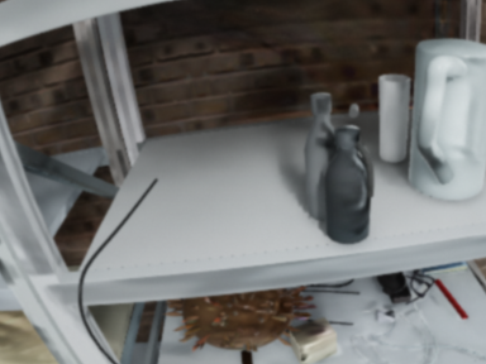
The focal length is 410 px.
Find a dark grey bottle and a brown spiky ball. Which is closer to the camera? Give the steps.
Dark grey bottle: pixel (341, 219), depth ≈ 57.8 cm
Brown spiky ball: pixel (224, 316), depth ≈ 80.1 cm
Comparison: 57.8 < 80.1
Closer to the camera: dark grey bottle
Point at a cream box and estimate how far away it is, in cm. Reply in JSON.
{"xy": [315, 340], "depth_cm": 86.9}
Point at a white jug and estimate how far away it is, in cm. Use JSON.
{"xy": [452, 144], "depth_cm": 61.9}
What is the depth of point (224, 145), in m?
0.970
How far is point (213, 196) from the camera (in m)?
0.765
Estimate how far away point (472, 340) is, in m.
0.902
